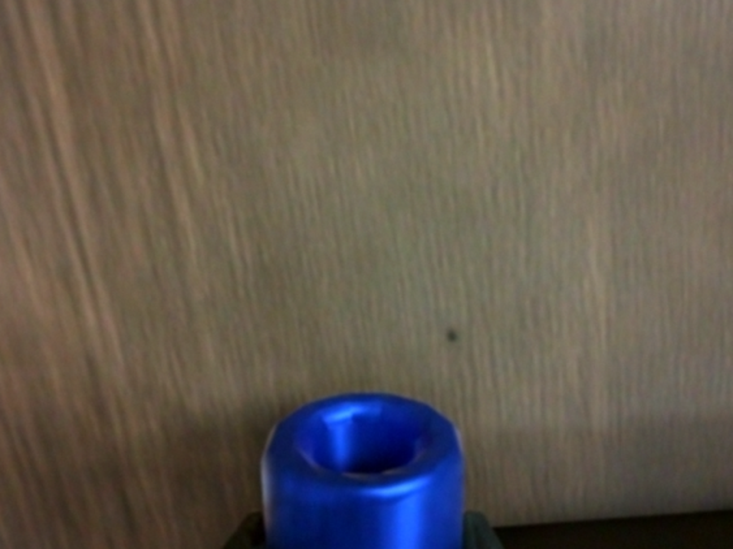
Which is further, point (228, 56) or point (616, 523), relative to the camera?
point (616, 523)

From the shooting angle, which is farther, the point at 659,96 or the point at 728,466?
the point at 728,466

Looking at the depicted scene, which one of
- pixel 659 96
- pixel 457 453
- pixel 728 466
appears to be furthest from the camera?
pixel 728 466

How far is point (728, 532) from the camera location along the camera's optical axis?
12.5 centimetres

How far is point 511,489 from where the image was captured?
0.130m

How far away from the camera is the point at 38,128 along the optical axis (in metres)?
0.110

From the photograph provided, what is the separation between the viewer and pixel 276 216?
0.373 feet

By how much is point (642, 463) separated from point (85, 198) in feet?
0.311

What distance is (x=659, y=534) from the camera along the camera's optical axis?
0.127 meters

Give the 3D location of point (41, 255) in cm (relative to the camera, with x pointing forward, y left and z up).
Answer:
(11.6, 4.7, 0.3)

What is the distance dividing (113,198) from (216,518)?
2.19 inches

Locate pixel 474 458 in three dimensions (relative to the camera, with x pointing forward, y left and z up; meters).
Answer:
(0.128, -0.017, -0.030)

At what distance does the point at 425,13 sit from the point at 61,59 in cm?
4.8

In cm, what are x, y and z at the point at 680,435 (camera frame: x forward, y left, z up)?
(12.6, -5.0, -2.6)

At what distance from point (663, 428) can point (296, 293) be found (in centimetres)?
6.2

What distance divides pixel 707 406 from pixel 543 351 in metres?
0.028

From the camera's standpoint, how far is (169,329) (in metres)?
0.121

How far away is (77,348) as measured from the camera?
0.400 ft

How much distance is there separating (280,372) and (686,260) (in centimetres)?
6.3

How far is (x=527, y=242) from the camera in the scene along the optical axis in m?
0.115

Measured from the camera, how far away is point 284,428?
0.091 meters

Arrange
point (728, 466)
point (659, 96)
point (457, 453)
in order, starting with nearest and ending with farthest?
point (457, 453) < point (659, 96) < point (728, 466)

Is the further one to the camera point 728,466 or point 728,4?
point 728,466
